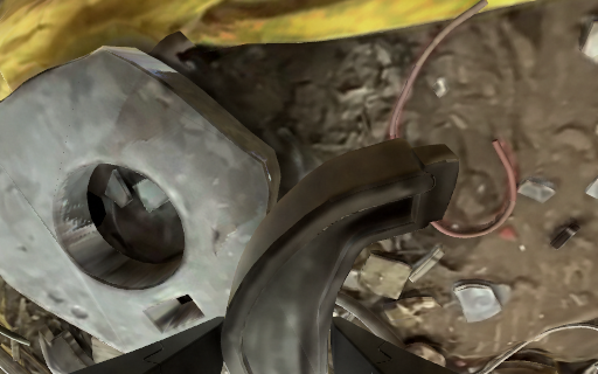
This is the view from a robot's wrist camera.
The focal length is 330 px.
From the lens, the dark grey curved scrap located at [393, 172] is about 9 cm away.
From the lens, the pinkish red wire located at [447, 29] is about 15 cm away.
From the lens, the small short stick located at [436, 257] is about 20 cm away.
From the lens, the flat beige flake located at [375, 276] is about 22 cm away.
From the lens, the bluish chip located at [478, 300] is about 21 cm away.
From the lens, the point at [329, 299] is about 11 cm away.
The straight-line distance between the small short stick located at [436, 257] and the dark grey curved scrap located at [393, 172] is 13 cm.
